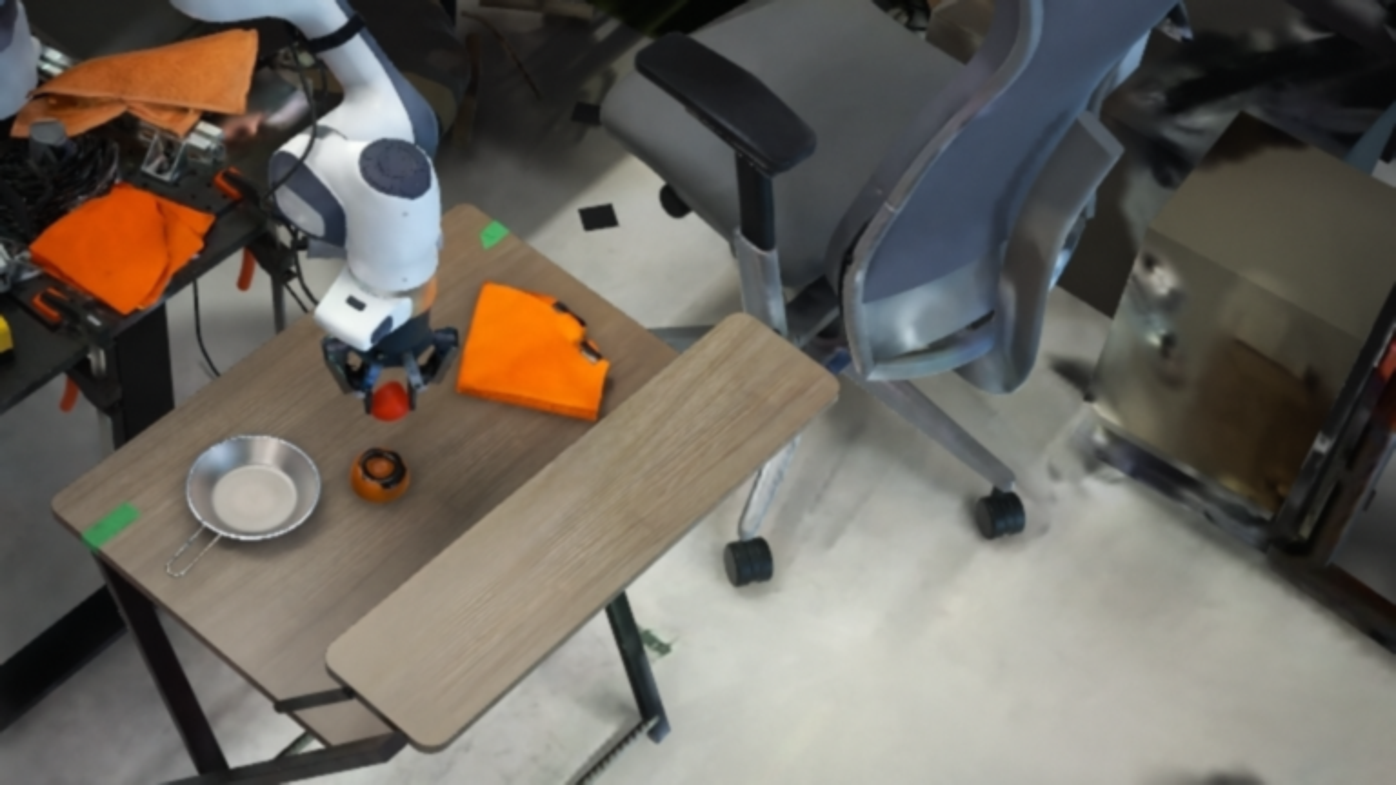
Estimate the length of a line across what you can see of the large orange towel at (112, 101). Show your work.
True span ≈ 27.4 cm
Edge pixels: (14, 122), (252, 73)
Apparent span = √((252 - 14)² + (122 - 73)²) = 243 px
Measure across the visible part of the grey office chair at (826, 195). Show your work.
True span ≈ 64.0 cm
Edge pixels: (605, 131), (1065, 265)
Apparent span = √((1065 - 605)² + (265 - 131)²) = 479 px
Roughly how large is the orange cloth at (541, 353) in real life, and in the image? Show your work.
True span ≈ 15.9 cm
Edge pixels: (468, 336), (606, 369)
Apparent span = √((606 - 468)² + (369 - 336)²) = 142 px
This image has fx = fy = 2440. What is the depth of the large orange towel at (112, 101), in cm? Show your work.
Distance = focal length × true span / apparent span = 2440 × 27.4 / 243 = 275.1 cm
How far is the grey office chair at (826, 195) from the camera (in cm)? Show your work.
Distance = focal length × true span / apparent span = 2440 × 64.0 / 479 = 326.0 cm
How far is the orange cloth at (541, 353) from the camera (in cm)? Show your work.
Distance = focal length × true span / apparent span = 2440 × 15.9 / 142 = 273.2 cm
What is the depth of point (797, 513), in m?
3.480
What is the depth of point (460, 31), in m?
4.045
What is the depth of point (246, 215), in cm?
279.6
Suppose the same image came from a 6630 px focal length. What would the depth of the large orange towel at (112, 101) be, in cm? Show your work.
Distance = focal length × true span / apparent span = 6630 × 27.4 / 243 = 747.6 cm
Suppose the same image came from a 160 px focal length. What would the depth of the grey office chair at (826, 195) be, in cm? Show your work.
Distance = focal length × true span / apparent span = 160 × 64.0 / 479 = 21.4 cm
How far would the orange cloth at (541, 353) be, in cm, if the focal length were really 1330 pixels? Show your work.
Distance = focal length × true span / apparent span = 1330 × 15.9 / 142 = 148.9 cm
